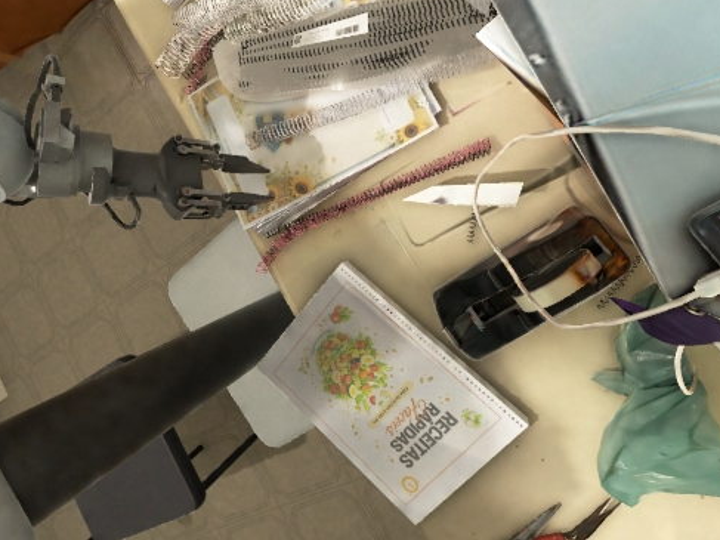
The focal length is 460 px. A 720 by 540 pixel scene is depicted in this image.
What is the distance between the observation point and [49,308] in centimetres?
185.3

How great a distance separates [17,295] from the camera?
1.90 metres

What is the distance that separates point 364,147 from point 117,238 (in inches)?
56.88

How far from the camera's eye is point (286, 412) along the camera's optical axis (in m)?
1.25

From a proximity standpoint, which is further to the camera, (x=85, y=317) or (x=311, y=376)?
(x=85, y=317)

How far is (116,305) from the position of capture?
1732 millimetres

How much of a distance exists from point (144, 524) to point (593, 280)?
1.24 m

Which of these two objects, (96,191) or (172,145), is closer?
(96,191)

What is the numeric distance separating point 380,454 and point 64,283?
1709mm

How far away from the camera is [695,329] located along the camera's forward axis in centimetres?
30.1

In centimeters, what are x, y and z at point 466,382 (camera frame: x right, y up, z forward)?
(12.6, -13.3, 58.4)

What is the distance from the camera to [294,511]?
1631mm

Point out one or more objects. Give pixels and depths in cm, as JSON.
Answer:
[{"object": "crumpled green plastic bag", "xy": [658, 432], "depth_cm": 46.4}, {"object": "white recipe booklet", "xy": [343, 389], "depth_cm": 63.9}]

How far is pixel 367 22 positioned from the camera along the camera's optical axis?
516 millimetres

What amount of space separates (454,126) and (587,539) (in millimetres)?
515

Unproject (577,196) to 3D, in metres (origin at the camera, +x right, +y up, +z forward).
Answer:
(0.239, 0.085, 0.524)

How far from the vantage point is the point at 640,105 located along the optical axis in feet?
0.92

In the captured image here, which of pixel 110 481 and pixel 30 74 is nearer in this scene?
pixel 110 481
